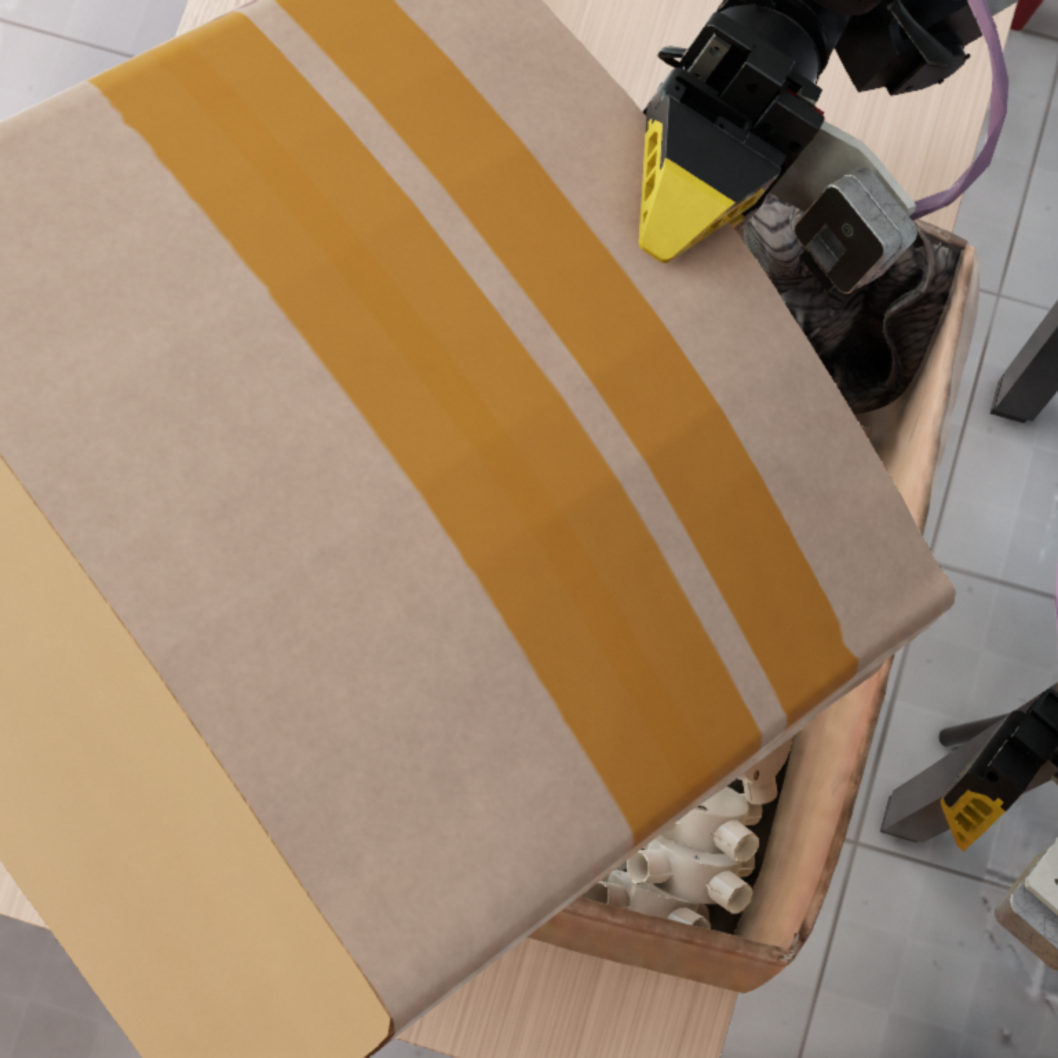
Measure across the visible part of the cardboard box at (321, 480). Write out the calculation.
Physical size ≈ 39.0 cm
Endpoints: (50, 97), (603, 877)
Size in pixels = √((603 − 50)² + (877 − 97)²) = 956 px
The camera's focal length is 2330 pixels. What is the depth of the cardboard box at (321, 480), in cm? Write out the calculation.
Depth = focal length × physical size / size in pixels = 2330 × 39.0 / 956 = 95.1 cm
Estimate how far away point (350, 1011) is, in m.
0.906
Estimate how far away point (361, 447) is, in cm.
93.7
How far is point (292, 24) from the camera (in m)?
1.009
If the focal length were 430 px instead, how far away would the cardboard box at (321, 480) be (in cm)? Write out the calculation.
Depth = focal length × physical size / size in pixels = 430 × 39.0 / 956 = 17.5 cm
